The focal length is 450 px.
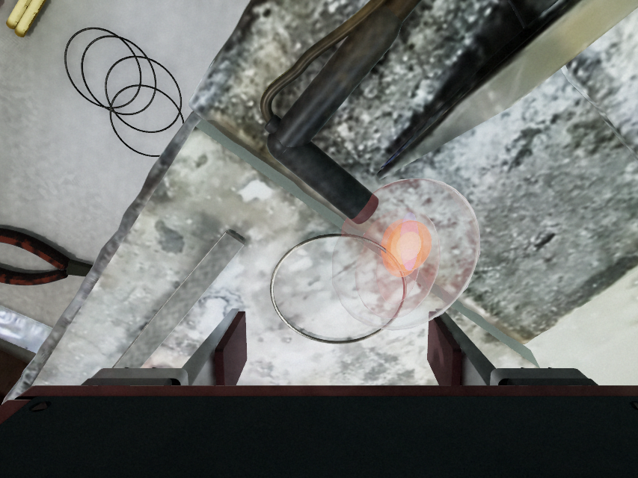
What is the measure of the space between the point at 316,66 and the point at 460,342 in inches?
4.48

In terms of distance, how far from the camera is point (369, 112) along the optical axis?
172 millimetres

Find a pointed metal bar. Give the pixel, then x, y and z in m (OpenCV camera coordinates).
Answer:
(464, 110), at (0.052, -0.046, 0.160)

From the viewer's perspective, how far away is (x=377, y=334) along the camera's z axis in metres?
0.216

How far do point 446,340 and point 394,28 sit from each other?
0.363 feet

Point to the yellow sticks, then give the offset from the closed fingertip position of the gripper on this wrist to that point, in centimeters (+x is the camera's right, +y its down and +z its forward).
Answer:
(23, 19), offset (-22.8, -20.8, 14.1)

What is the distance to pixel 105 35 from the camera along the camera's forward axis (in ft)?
1.146

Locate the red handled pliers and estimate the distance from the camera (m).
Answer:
(81, 267), 0.441 m

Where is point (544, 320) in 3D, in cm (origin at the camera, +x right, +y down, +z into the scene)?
(11.3, 4.0, 22.0)

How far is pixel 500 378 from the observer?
0.122 metres

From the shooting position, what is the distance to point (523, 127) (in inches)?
6.79

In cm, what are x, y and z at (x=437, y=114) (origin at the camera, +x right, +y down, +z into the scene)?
(4.5, -4.7, 16.7)

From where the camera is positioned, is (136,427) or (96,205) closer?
(136,427)

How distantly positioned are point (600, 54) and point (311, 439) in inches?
6.27

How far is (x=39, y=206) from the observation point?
1.396 feet

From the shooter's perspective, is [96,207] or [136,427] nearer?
[136,427]

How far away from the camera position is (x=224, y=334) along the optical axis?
174 mm

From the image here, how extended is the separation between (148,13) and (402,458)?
359 mm

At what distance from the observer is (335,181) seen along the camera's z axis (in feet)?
0.567

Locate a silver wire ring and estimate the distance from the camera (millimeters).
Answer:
(316, 340), 219 millimeters

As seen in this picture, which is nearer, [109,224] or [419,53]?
[419,53]
